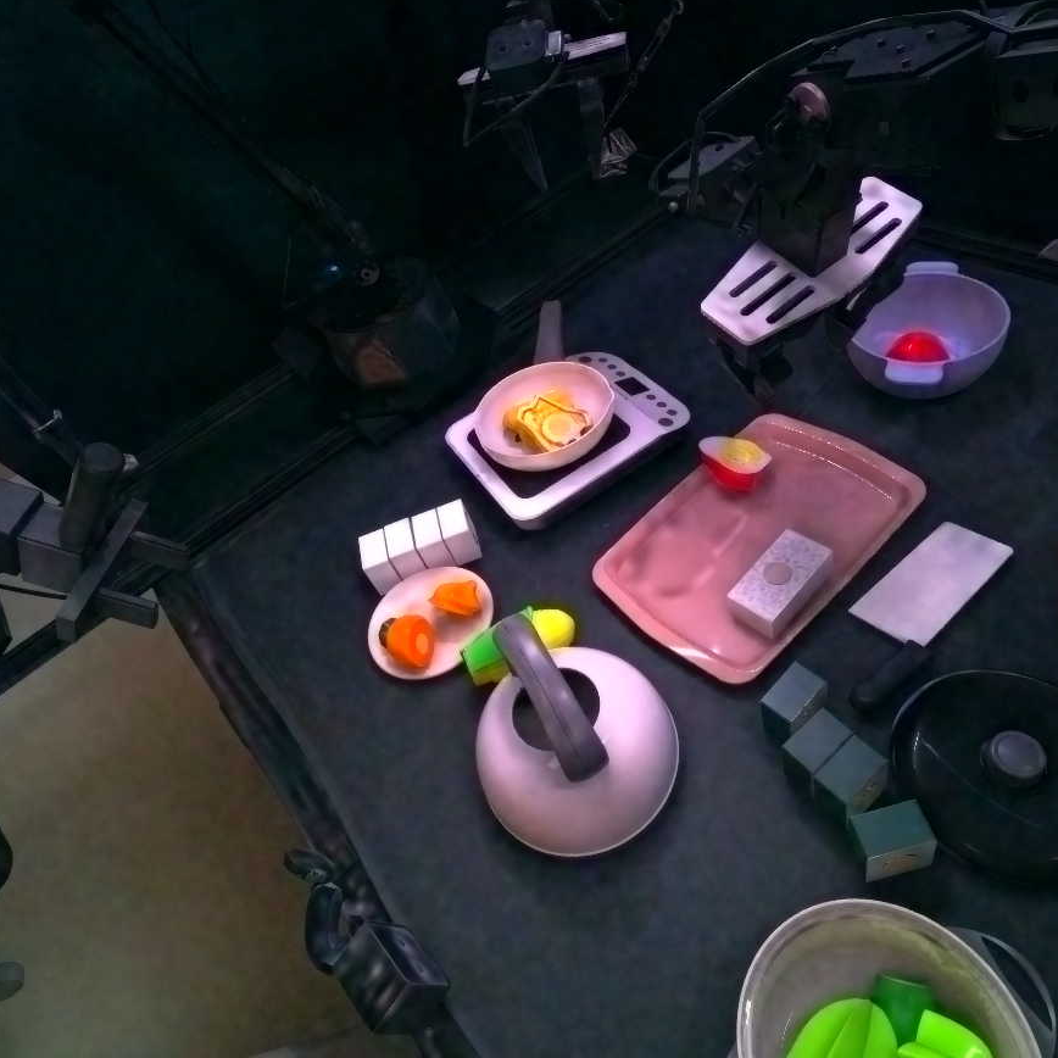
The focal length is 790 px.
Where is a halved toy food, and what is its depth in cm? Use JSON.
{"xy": [724, 461], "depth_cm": 59.8}
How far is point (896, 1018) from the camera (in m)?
0.36
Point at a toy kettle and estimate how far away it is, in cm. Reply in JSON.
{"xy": [577, 752], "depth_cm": 40.5}
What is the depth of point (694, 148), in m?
0.39
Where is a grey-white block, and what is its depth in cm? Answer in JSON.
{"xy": [798, 560], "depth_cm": 53.4}
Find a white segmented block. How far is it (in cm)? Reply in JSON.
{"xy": [457, 514], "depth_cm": 63.2}
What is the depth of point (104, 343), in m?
0.79
